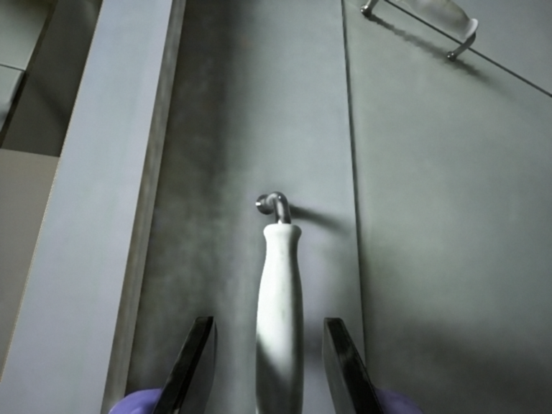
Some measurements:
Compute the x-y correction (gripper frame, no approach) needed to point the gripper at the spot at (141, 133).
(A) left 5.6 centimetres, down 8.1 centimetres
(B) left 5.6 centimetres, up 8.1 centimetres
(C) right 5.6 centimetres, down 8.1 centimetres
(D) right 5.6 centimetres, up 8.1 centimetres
B

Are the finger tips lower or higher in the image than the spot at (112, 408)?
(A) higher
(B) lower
A

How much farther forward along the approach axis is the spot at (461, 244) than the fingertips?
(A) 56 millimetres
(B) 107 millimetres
B

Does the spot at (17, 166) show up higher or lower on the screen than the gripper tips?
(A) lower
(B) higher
B

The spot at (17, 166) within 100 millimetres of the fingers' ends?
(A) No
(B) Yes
A

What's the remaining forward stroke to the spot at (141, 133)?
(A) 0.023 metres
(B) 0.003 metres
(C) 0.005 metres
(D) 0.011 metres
A

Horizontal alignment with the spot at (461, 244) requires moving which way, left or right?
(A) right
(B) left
A

